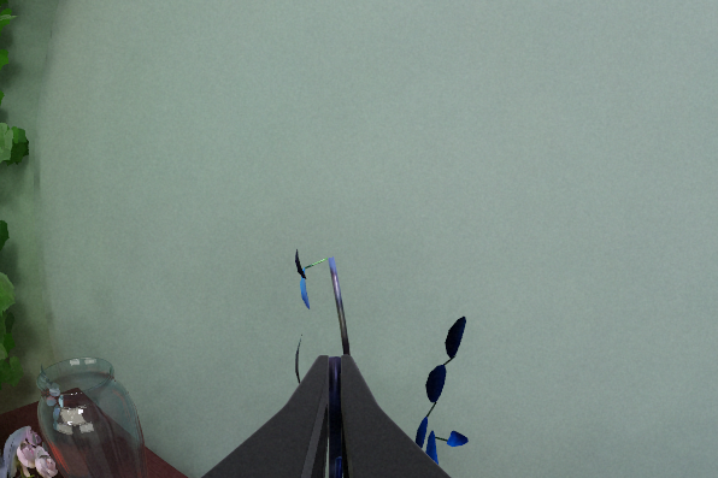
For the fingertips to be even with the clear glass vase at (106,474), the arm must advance 32 millimetres.
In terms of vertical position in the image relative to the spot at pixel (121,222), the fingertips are further down.
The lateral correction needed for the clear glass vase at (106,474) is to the left.
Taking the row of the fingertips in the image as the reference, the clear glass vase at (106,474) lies below it.
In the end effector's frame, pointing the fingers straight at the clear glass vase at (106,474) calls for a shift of 204 millimetres to the left and 192 millimetres down.
